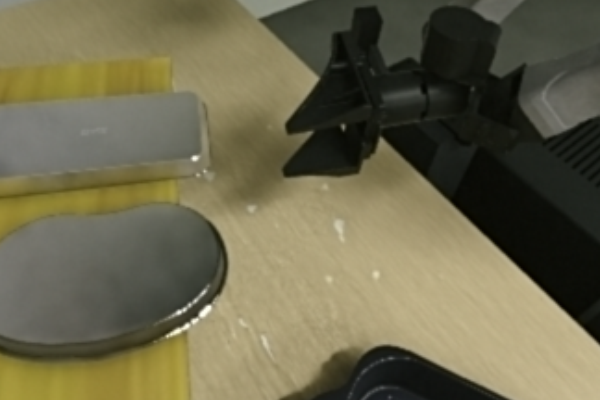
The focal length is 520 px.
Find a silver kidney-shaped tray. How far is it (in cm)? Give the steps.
Location: (165, 289)
Opposite edges: (91, 215), (108, 358)
Size in the image = √((108 − 91)² + (358 − 215)²) = 144 px
Actual size ≈ 11.9 cm
Depth = focal length × actual size ÷ size in the image = 520 × 11.9 ÷ 144 = 43.0 cm
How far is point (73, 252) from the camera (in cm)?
41.8
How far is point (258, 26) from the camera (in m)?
0.938
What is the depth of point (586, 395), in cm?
56.5
